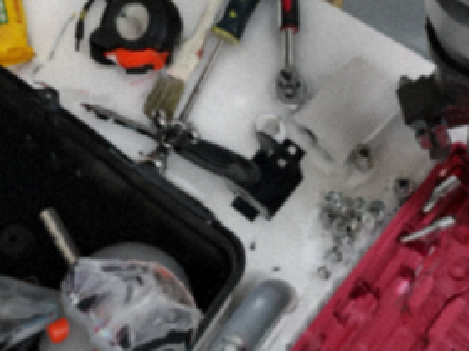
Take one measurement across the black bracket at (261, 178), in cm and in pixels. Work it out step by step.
True span: about 8.2 cm
Opposite edges: (236, 209), (292, 140)
Span in pixels = sqrt((292 - 236)^2 + (209 - 140)^2) = 89 px
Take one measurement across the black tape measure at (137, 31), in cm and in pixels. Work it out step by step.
True span: about 7.8 cm
Opposite edges: (100, 19), (178, 44)
Span in pixels = sqrt((178 - 100)^2 + (44 - 19)^2) = 82 px
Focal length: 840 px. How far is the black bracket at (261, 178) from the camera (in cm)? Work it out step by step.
Distance = focal length * true span / span in pixels = 840 * 8.2 / 89 = 77.4 cm
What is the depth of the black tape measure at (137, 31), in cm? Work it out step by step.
Distance = focal length * true span / span in pixels = 840 * 7.8 / 82 = 79.9 cm
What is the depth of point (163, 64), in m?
0.808
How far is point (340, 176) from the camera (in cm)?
75.4
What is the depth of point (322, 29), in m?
0.813
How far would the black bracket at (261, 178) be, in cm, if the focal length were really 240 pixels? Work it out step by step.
Distance = focal length * true span / span in pixels = 240 * 8.2 / 89 = 22.1 cm
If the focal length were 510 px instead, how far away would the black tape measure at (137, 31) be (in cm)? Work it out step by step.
Distance = focal length * true span / span in pixels = 510 * 7.8 / 82 = 48.5 cm
